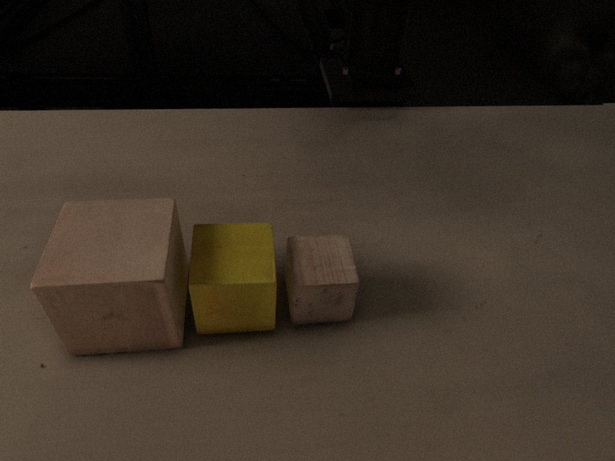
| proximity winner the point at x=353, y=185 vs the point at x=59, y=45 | point at x=353, y=185 |
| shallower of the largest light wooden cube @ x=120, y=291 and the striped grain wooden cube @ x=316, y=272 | largest light wooden cube |
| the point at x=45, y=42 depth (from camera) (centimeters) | 72 |
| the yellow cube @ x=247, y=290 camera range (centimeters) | 31 |
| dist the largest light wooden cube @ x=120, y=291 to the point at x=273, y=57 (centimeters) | 57 |
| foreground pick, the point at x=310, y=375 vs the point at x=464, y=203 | point at x=310, y=375 |
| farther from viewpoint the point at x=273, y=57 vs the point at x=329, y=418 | point at x=273, y=57 |
